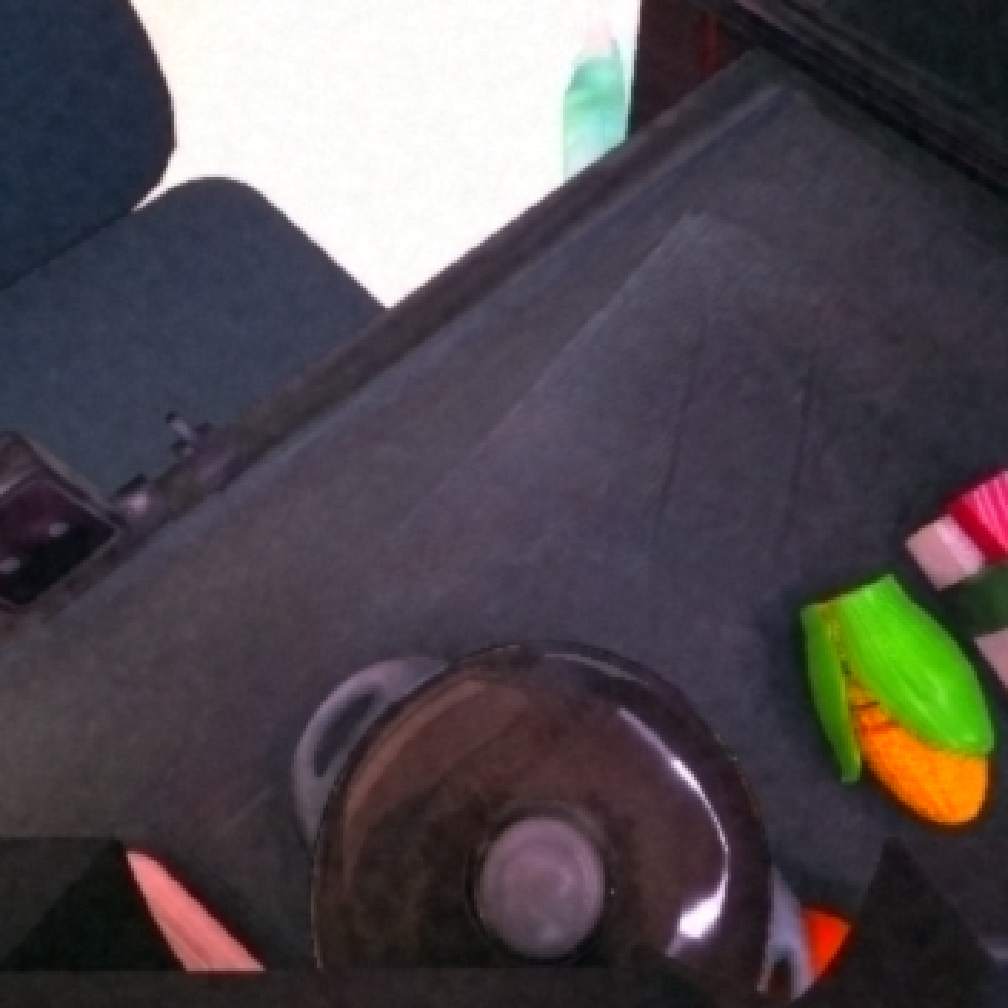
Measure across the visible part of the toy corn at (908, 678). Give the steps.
True span ≈ 3.0 cm
Endpoints: (881, 705), (950, 639)
Span in pixels = √((950 - 881)² + (705 - 639)²) = 95 px
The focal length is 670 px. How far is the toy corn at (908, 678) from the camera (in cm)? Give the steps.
Distance = focal length × true span / span in pixels = 670 × 3.0 / 95 = 21.2 cm
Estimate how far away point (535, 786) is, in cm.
16.5
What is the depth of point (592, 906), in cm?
14.3
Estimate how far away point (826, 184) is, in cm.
32.9
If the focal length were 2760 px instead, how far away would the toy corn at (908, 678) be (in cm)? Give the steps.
Distance = focal length × true span / span in pixels = 2760 × 3.0 / 95 = 87.2 cm
